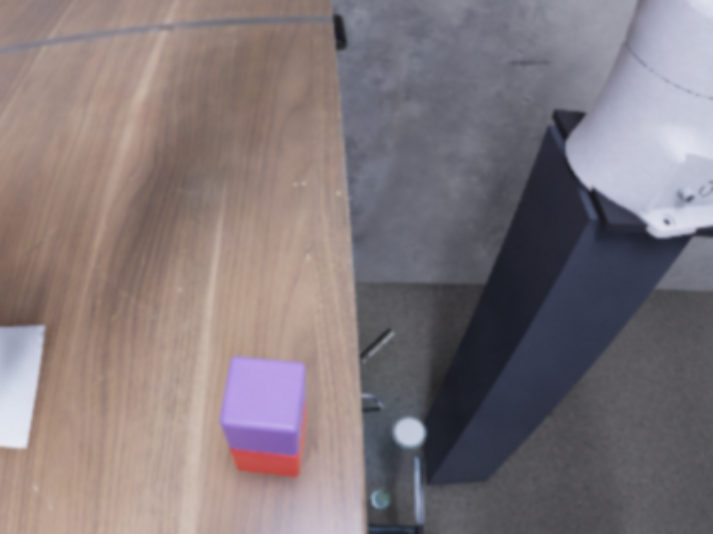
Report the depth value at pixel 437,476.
roughly 45.2 inches
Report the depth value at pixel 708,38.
roughly 14.7 inches
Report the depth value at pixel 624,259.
roughly 22.4 inches
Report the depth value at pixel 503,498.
roughly 46.9 inches
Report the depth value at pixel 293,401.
roughly 11.5 inches
